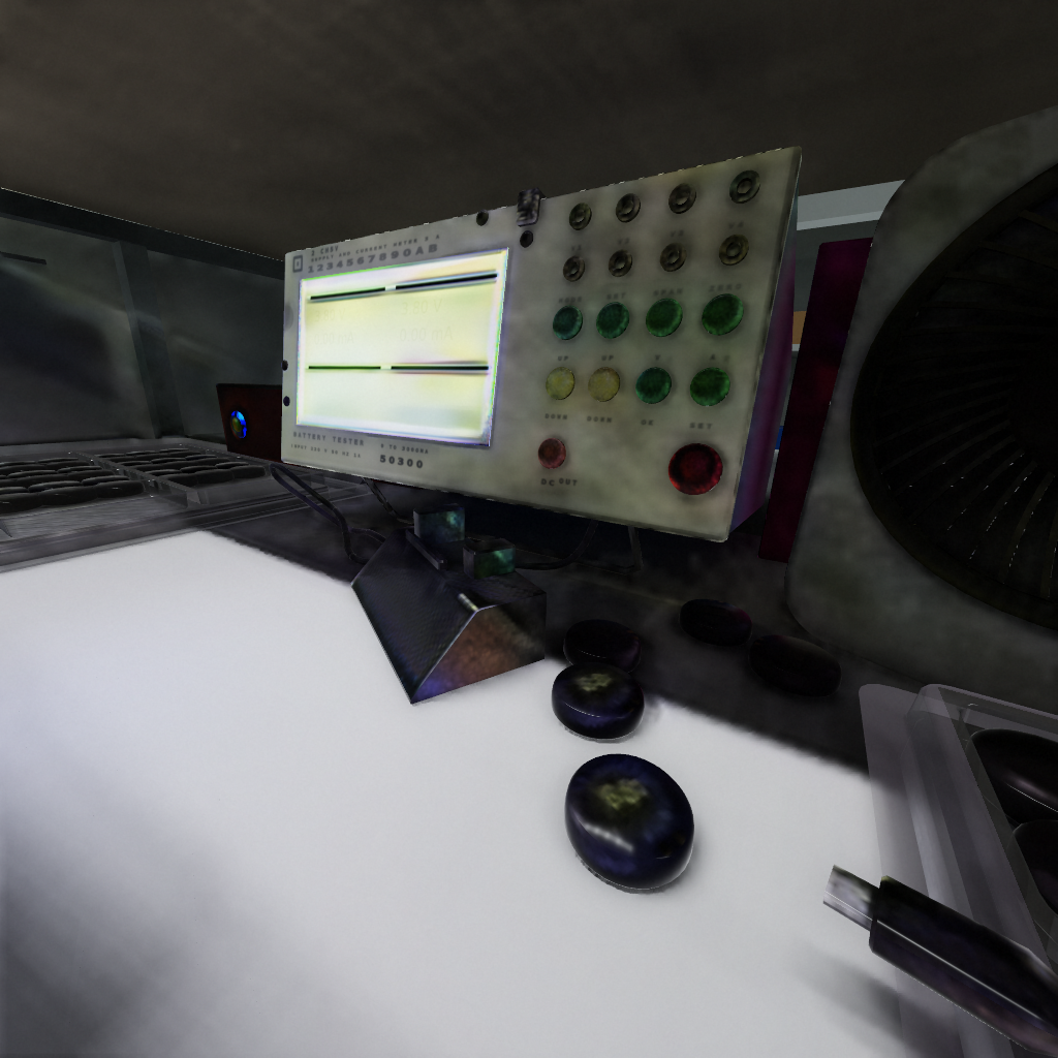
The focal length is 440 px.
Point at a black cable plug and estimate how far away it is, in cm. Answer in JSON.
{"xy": [1024, 997], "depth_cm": 5.7}
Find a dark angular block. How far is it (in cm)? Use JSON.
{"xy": [470, 630], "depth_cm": 15.6}
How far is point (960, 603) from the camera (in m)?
0.16
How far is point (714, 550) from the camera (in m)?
0.31
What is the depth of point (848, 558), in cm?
18.6
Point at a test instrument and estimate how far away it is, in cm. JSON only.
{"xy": [560, 323], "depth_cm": 18.9}
